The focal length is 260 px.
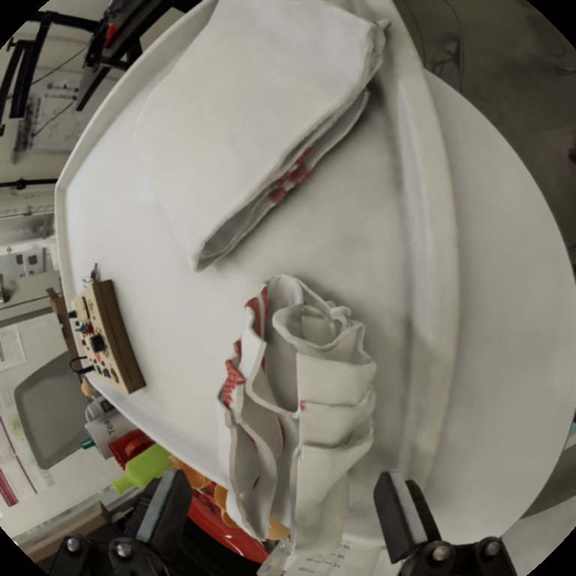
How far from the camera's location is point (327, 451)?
68 mm

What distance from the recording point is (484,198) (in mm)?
89

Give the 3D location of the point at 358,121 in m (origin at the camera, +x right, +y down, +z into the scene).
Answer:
(0.035, -0.083, 0.107)

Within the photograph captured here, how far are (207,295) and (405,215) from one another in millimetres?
144

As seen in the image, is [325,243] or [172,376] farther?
[172,376]

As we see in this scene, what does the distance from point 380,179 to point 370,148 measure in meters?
0.017

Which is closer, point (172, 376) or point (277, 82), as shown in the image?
point (277, 82)

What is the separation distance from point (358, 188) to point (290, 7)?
100mm

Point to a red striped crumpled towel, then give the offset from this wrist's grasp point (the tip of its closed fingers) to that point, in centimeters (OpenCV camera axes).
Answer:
[266, 420], offset (-0.9, -1.0, 2.8)

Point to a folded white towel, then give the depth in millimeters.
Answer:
(232, 169), 123 millimeters

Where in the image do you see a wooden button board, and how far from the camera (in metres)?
[102,316], 0.260 metres

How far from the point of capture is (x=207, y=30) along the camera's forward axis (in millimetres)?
109

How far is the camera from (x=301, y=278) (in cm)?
14.2

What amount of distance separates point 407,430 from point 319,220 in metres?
0.122

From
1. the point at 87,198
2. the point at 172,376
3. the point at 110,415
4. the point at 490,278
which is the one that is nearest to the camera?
the point at 490,278

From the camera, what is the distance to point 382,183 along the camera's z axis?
10.9 cm

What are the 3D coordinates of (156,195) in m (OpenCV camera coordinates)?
(-0.090, -0.063, 0.152)

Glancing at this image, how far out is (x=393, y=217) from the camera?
0.110m

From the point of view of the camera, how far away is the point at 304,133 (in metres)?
0.097

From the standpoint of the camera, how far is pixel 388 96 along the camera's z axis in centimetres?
9.0
